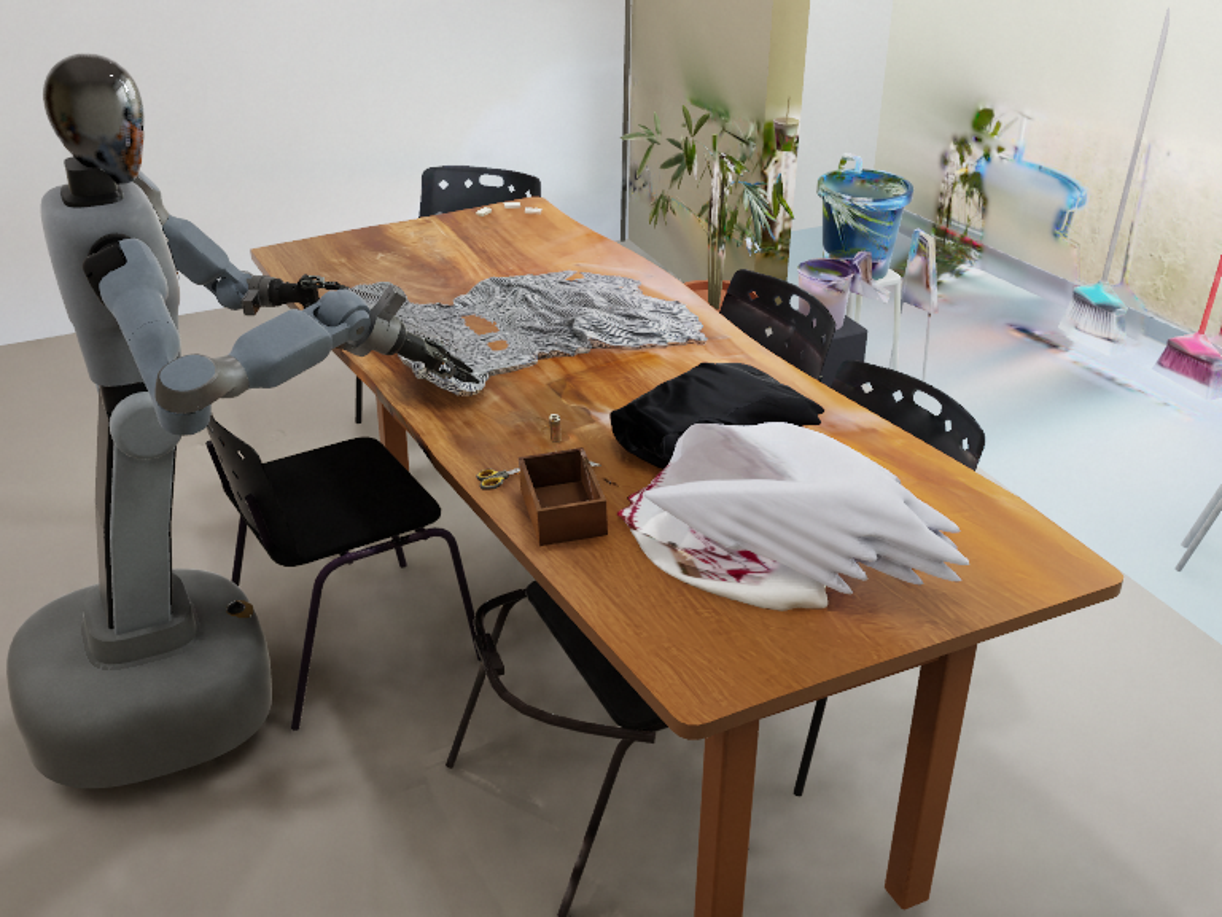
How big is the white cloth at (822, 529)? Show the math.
Real size ≈ 56.7 cm
Edge pixels: (652, 479), (951, 568)
Size in the image = √((951 - 652)² + (568 - 479)²) = 312 px
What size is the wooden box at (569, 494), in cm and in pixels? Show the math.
Real size ≈ 15.7 cm
Edge pixels: (525, 502), (601, 489)
Size in the image = √((601 - 525)² + (502 - 489)²) = 77 px
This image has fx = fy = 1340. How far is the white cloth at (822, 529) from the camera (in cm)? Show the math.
Distance = focal length · real size / size in the image = 1340 · 56.7 / 312 = 243.5 cm
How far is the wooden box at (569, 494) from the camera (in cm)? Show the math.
Distance = focal length · real size / size in the image = 1340 · 15.7 / 77 = 273.2 cm
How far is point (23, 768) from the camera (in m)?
3.079
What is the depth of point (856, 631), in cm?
231.1
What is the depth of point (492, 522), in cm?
262.6
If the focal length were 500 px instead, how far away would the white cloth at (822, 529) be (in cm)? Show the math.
Distance = focal length · real size / size in the image = 500 · 56.7 / 312 = 90.9 cm
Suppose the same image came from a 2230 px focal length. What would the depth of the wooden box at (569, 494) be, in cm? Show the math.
Distance = focal length · real size / size in the image = 2230 · 15.7 / 77 = 454.7 cm
